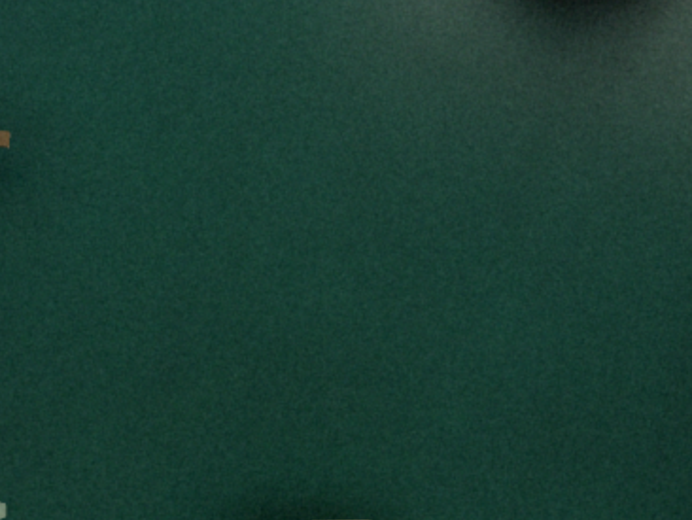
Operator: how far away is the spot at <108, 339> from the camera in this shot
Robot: around 14.6 centimetres
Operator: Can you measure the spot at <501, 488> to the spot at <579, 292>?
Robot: around 2.3 centimetres
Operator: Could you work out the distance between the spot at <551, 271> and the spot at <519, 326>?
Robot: around 0.7 centimetres
